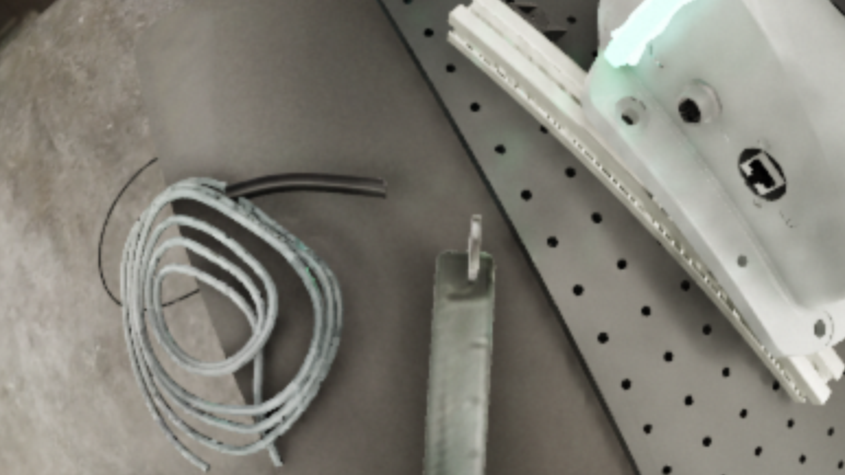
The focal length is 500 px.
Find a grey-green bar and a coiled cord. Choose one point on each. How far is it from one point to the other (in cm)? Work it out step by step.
Grey-green bar: pixel (473, 338), depth ≈ 19.0 cm
Coiled cord: pixel (327, 329), depth ≈ 20.7 cm
Offset in the image plane ≈ 6.1 cm
Depth offset = 20.7 - 19.0 = 1.7 cm
Total distance = sqrt(offset in the image plane^2 + depth offset^2) = sqrt(6.1^2 + 1.7^2) = 6.3 cm
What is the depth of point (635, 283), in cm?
22.0
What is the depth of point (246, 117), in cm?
25.5
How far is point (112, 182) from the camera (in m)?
1.042
